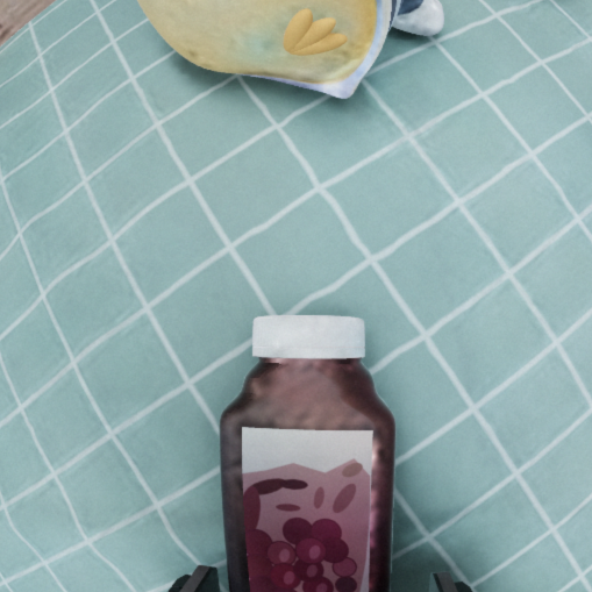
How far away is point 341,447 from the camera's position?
129 mm

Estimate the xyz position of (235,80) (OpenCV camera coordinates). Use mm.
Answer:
(-32, -106, 193)

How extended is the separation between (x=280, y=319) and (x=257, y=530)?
2.87 inches

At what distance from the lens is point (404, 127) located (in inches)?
7.11

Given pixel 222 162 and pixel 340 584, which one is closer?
pixel 340 584

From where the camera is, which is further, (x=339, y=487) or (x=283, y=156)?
(x=283, y=156)

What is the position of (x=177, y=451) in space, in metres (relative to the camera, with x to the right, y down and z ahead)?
(-0.054, 0.068, 0.176)

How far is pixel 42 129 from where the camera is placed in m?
0.205

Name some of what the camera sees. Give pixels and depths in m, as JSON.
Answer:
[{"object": "dark reddish-brown juice bottle", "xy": [289, 506], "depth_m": 0.129}]

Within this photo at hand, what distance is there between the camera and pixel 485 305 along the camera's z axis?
0.168 meters

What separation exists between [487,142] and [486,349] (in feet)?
0.314

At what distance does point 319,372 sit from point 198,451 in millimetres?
78

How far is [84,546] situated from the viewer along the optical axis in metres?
0.172

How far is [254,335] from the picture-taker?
5.85 inches

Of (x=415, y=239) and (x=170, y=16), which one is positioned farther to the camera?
(x=415, y=239)

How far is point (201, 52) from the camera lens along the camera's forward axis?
156 mm

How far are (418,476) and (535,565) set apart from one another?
3.19 inches

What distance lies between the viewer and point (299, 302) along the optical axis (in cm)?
17.7
